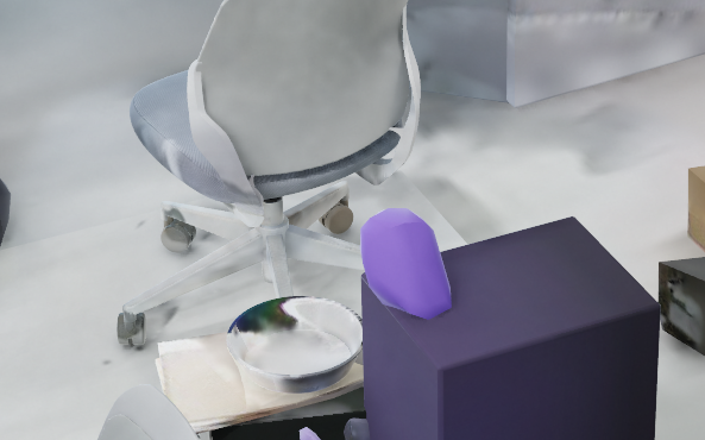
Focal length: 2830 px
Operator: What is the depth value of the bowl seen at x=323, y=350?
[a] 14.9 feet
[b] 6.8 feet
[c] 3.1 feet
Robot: a
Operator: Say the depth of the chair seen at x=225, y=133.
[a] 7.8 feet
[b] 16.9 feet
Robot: b
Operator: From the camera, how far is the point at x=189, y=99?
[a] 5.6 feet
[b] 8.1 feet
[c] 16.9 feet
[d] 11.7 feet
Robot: c
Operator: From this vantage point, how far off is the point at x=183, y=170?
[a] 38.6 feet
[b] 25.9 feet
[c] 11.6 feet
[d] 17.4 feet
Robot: d
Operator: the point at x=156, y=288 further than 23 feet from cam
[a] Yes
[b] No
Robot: b
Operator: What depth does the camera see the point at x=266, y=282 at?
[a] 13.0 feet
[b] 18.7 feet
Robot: b
